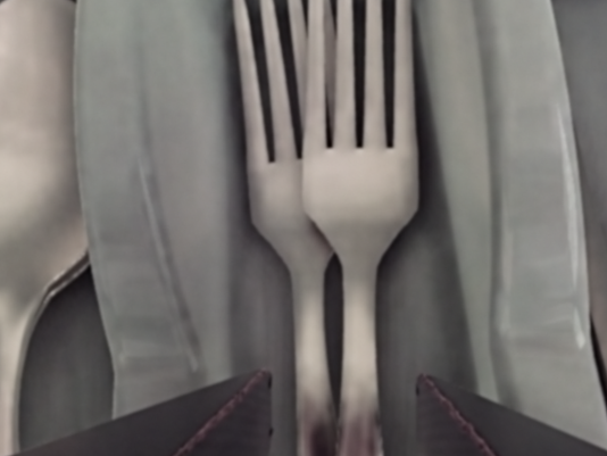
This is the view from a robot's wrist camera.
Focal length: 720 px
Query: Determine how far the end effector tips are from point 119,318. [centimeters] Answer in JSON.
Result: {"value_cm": 3.9}
